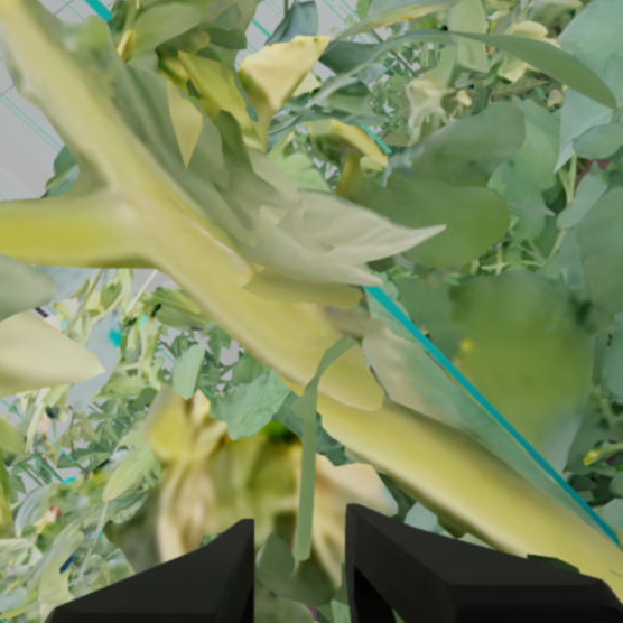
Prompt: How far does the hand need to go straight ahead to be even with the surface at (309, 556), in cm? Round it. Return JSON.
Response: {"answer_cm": 3}

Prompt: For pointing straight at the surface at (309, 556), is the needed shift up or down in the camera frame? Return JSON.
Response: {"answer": "down"}

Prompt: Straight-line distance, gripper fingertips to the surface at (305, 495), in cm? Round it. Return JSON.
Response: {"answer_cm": 2}

